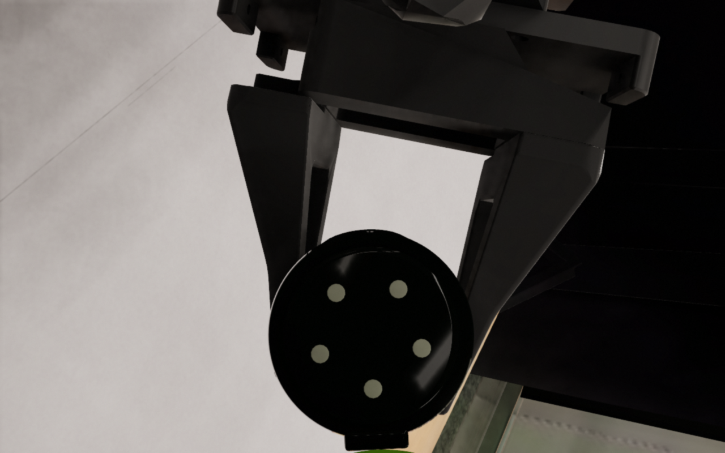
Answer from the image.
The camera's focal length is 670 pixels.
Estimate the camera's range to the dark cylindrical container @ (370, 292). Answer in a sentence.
It's 5.0 inches away.
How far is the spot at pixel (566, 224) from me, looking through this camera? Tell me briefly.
About 63.9 inches from the camera.
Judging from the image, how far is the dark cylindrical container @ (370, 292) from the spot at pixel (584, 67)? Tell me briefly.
Approximately 3.4 inches.
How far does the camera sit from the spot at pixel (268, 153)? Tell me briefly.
Estimated at 6.2 inches.
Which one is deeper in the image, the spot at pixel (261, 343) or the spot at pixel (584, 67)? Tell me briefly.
Looks like the spot at pixel (261, 343).
